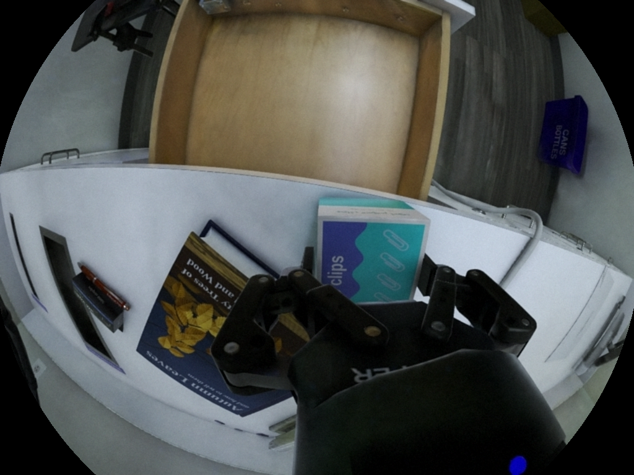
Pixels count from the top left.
(1) Camera-to-surface at column 287, row 347 range, in centimeters? Tell me briefly.
Solution: 18.9 cm from the camera.
(2) Which is the more distant of the red pen at column 111, row 295 and the surface at column 493, row 224? Tell me briefly.
Solution: Farther: the red pen at column 111, row 295
(3) What distance is there between the surface at column 340, row 31 and the red pen at column 111, row 295, in centimeters? Answer in a sentence.
Solution: I get 52.8 cm.
(4) is the camera less than 50 cm away from the blue recycling bin at column 551, row 142
Solution: no
(5) From the camera, how far is the surface at column 340, row 31, in centimeters? Tell me briefly.
Solution: About 24.0 cm from the camera.
(6) So how far away from us is the surface at column 434, row 144 in this picture, in centimeters? Tell me briefly.
Solution: 22.7 cm, roughly.
